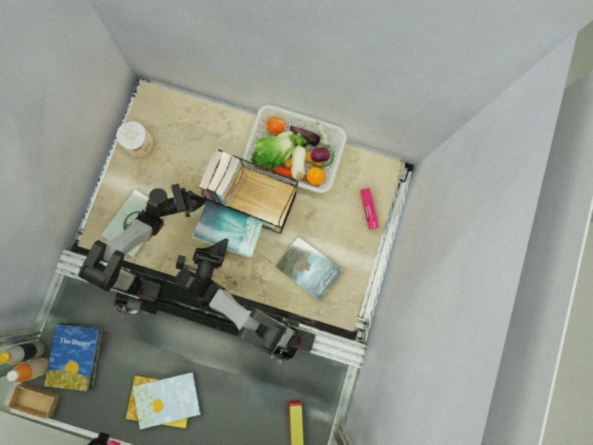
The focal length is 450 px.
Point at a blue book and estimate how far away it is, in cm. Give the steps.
Pixel: (238, 225)
Opposite edges: (199, 218), (257, 240)
Size in the image = sqrt((257 - 199)**2 + (240 - 218)**2) = 62 px
Real size ~ 21.5 cm
Distance from the camera = focal length * real size / size in the image = 450 * 21.5 / 62 = 156.0 cm
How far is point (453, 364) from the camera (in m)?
0.943
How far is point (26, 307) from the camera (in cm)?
156.8
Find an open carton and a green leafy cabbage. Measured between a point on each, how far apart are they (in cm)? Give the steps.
Open carton: pixel (24, 401), depth ~ 160.6 cm
Green leafy cabbage: pixel (272, 157), depth ~ 168.6 cm
Offset across the image ~ 125.3 cm
Depth offset = 168.6 - 160.6 = 8.0 cm
Straight-line distance = sqrt(offset across the image**2 + depth offset**2) = sqrt(125.3**2 + 8.0**2) = 125.6 cm
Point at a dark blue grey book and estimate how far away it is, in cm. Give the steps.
Pixel: (299, 259)
Opposite edges: (286, 251), (332, 285)
Size in the image = sqrt((332 - 286)**2 + (285 - 251)**2) = 57 px
Real size ~ 21.6 cm
Distance from the camera = focal length * real size / size in the image = 450 * 21.6 / 57 = 170.5 cm
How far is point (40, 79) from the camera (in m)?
1.257
